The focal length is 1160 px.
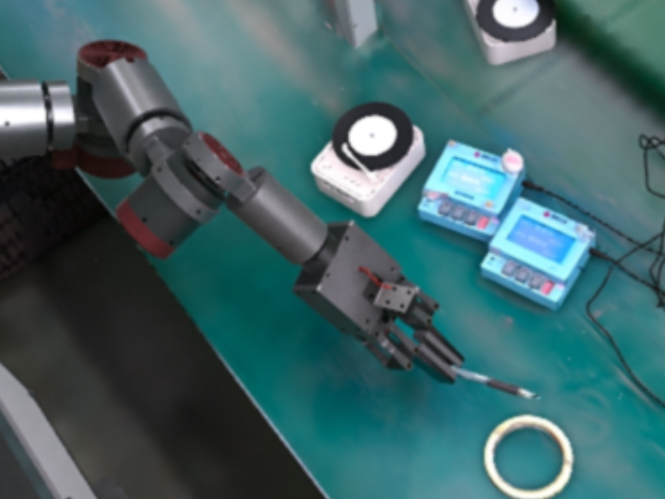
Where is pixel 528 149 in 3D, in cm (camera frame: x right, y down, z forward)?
(25.3, -12.9, 149.4)

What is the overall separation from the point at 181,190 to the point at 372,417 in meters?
0.444

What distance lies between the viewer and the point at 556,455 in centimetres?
127.9

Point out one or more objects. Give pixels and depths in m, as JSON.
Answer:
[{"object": "yellow tape roll", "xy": [563, 478], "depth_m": 1.253}, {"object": "blue tester", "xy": [542, 270], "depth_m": 1.338}, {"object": "white record player", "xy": [503, 6], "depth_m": 1.550}]

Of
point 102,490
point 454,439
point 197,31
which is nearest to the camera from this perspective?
point 102,490

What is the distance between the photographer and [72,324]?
2.281 metres

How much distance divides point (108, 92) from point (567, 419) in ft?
2.019

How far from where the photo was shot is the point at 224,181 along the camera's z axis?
101.7 cm

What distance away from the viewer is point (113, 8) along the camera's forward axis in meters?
1.706

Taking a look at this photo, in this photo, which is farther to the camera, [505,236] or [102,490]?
[505,236]

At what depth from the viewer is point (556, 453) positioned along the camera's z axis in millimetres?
1280

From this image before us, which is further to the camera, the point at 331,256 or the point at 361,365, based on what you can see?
the point at 361,365

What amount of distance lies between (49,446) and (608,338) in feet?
2.221

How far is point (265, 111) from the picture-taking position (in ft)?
5.150

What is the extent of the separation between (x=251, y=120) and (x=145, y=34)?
0.771 ft

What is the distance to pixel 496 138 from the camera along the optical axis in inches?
59.45

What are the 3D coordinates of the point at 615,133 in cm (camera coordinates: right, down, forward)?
(36.3, -14.9, 148.6)

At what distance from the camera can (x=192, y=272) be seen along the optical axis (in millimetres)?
1465
